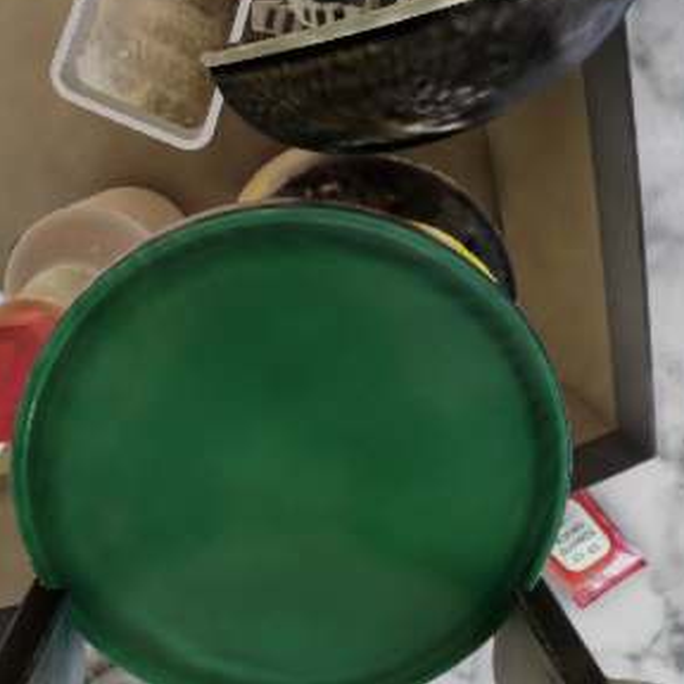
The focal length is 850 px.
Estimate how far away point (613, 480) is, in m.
0.367
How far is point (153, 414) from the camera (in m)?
0.130
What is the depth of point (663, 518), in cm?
37.3
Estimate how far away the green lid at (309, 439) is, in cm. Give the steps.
Real size ≈ 8.8 cm
Opposite edges: (97, 652), (481, 268)
Size in the image = sqrt((481 - 97)^2 + (652 - 268)^2) = 543 px
Depth = focal length * real size / size in the image = 850 * 8.8 / 543 = 13.8 cm
